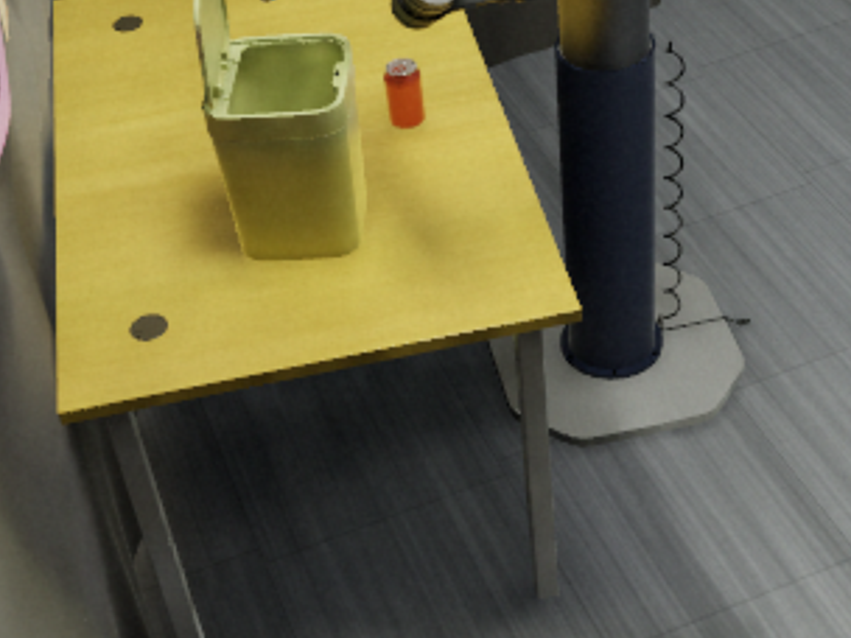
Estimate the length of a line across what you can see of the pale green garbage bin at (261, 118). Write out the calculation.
Real size ≈ 22.9 cm
Edge pixels: (202, 108), (355, 93)
Apparent size = √((355 - 202)² + (108 - 93)²) = 154 px
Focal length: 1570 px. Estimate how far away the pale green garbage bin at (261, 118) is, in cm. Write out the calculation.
Depth = focal length · real size / apparent size = 1570 · 22.9 / 154 = 233.5 cm
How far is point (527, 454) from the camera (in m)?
2.59
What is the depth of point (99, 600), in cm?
237.7
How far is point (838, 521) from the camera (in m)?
2.92
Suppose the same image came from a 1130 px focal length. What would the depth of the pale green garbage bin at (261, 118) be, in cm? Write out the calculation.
Depth = focal length · real size / apparent size = 1130 · 22.9 / 154 = 168.0 cm
